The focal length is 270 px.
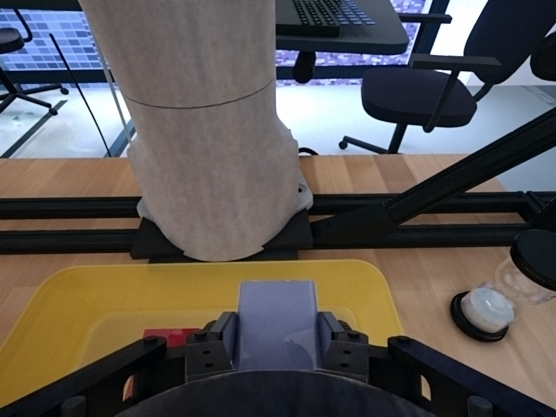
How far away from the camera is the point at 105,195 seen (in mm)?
365

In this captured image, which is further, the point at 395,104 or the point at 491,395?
the point at 395,104

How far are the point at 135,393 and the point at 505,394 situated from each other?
0.383 feet

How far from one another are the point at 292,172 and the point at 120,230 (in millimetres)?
201

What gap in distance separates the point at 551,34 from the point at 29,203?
654mm

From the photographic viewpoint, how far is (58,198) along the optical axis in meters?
0.332

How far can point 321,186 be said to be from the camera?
37.8cm

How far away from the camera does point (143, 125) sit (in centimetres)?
17.7

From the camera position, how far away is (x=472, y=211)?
341 millimetres

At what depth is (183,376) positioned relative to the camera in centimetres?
10.4

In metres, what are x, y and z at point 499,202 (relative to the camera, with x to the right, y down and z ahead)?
(0.269, -0.007, 0.331)

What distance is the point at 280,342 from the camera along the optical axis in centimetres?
14.1

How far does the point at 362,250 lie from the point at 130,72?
0.264m

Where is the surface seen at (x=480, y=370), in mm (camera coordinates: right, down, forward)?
(166, 133, 224)

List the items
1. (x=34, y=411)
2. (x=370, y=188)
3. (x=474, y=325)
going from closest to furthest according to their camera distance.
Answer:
(x=34, y=411)
(x=474, y=325)
(x=370, y=188)

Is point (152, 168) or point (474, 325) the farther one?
point (474, 325)

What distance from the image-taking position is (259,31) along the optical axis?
153 mm
